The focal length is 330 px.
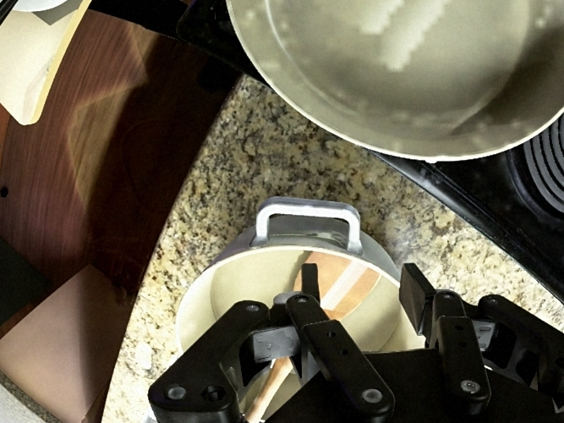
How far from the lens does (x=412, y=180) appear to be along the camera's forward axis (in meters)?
0.270

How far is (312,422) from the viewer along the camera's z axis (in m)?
0.066

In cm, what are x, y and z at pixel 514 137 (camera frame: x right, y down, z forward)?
(16.2, -5.5, 18.7)

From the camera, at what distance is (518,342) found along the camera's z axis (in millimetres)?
90

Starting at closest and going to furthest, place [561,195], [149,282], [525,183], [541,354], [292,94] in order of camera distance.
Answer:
1. [541,354]
2. [292,94]
3. [561,195]
4. [525,183]
5. [149,282]

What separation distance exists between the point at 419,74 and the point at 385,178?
0.126m

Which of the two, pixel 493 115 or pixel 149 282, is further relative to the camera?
pixel 149 282

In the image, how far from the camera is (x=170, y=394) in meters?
0.071

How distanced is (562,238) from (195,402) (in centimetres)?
37.4

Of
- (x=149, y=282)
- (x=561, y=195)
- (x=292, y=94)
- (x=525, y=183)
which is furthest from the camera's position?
(x=149, y=282)

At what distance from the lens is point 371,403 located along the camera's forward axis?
62mm

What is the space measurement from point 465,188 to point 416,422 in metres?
0.256

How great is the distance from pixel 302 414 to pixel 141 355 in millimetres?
507

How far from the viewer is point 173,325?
1.442ft

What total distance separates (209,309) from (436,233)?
0.909 ft

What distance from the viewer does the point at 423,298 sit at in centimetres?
12.6

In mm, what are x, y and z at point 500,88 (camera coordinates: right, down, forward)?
(178, -106, 218)

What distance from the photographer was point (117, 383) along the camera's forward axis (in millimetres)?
519

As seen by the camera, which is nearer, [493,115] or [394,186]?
[493,115]

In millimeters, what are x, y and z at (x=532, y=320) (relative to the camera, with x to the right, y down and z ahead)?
(90, 40, 90)

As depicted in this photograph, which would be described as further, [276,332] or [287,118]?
[287,118]

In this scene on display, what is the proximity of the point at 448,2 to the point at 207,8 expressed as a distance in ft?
0.665

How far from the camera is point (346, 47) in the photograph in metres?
0.236
